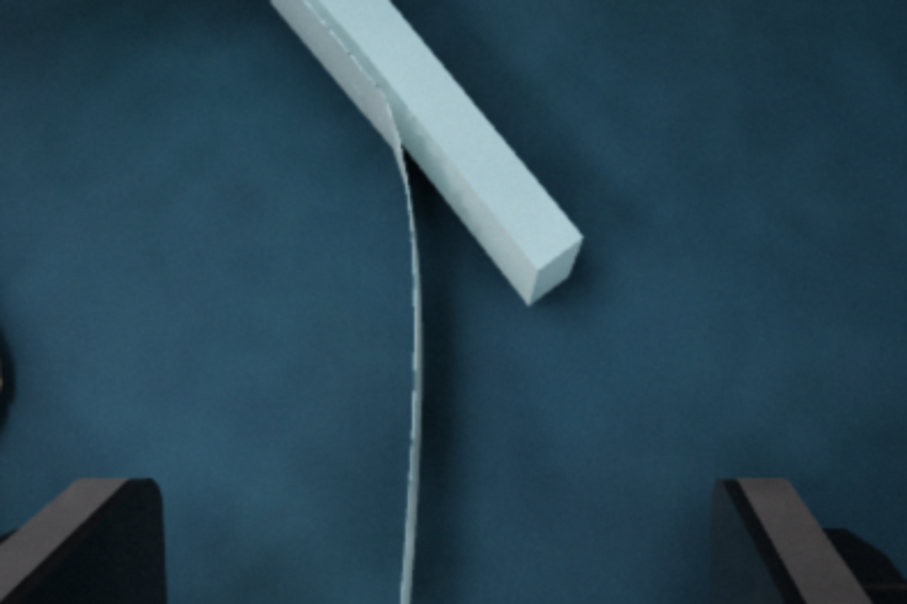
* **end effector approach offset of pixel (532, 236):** 25 mm
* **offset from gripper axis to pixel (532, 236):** 10 mm right, 31 mm up
